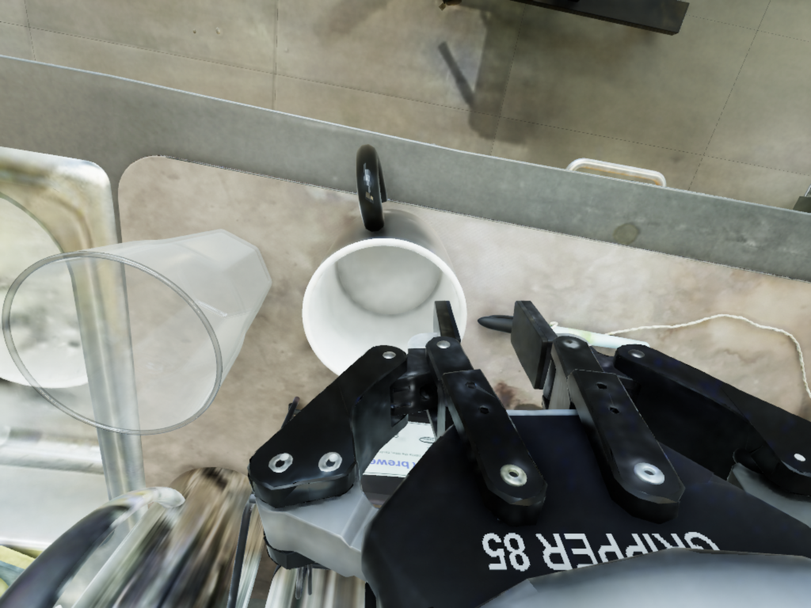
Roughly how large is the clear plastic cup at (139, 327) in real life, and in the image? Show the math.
Physical size ≈ 9.5 cm
Edges: (128, 241), (154, 434)
Apparent size = √((154 - 128)² + (434 - 241)²) = 195 px
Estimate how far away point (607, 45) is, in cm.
95.6
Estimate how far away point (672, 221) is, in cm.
27.1
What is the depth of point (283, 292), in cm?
28.2
